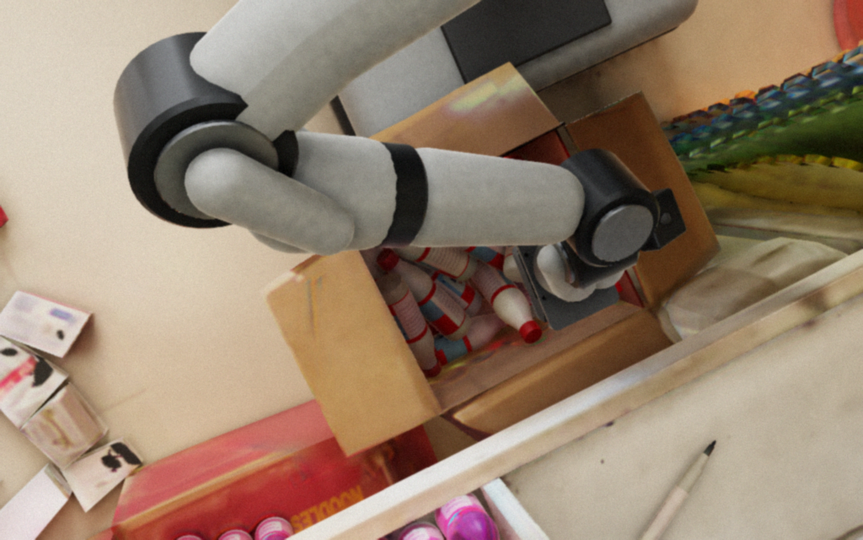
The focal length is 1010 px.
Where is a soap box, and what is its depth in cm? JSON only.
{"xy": [17, 324], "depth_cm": 129.4}
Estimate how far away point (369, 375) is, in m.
1.10
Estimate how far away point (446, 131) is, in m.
1.12
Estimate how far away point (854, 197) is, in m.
1.32
